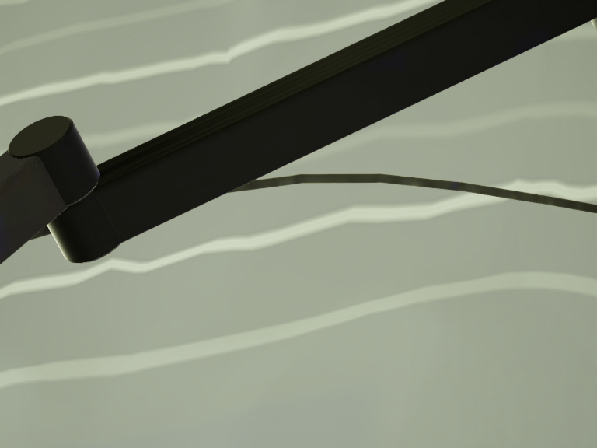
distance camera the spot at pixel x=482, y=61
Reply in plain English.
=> The camera's distance to the spot at pixel x=482, y=61 comes out to 82.0 centimeters.
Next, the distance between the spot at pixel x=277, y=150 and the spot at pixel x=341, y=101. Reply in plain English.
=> Measured in 3D, the distance from the spot at pixel x=277, y=150 to the spot at pixel x=341, y=101 is 2.9 centimeters.
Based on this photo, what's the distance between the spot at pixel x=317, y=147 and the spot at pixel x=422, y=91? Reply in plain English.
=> The distance of the spot at pixel x=317, y=147 from the spot at pixel x=422, y=91 is about 4.3 centimeters.
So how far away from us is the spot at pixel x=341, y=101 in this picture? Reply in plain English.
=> From the lens, the spot at pixel x=341, y=101 is about 81.6 centimeters away.
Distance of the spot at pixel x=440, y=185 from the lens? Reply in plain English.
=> The spot at pixel x=440, y=185 has a depth from the camera of 93.1 centimeters.
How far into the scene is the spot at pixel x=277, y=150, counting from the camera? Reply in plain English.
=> The spot at pixel x=277, y=150 sits 82.0 centimeters from the camera.
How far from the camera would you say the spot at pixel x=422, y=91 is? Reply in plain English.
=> The depth of the spot at pixel x=422, y=91 is 82.1 centimeters.
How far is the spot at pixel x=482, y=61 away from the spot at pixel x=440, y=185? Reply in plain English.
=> From the spot at pixel x=482, y=61 to the spot at pixel x=440, y=185 it is 11.9 centimeters.
